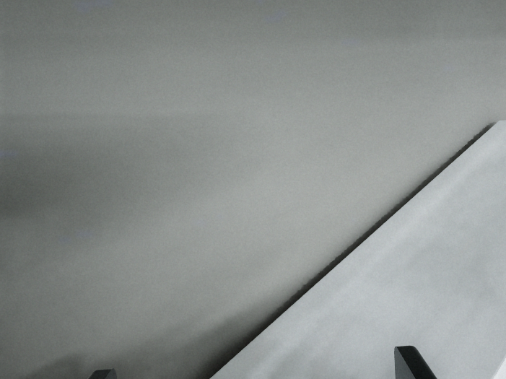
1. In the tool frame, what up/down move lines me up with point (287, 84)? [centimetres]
10.3 cm up
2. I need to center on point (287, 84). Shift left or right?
right
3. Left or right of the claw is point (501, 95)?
right
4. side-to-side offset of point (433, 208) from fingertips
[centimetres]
9.7 cm to the right
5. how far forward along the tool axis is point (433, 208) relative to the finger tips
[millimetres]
109 mm
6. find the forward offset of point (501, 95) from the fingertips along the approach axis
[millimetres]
230 mm
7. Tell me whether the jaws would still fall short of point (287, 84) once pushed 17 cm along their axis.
no
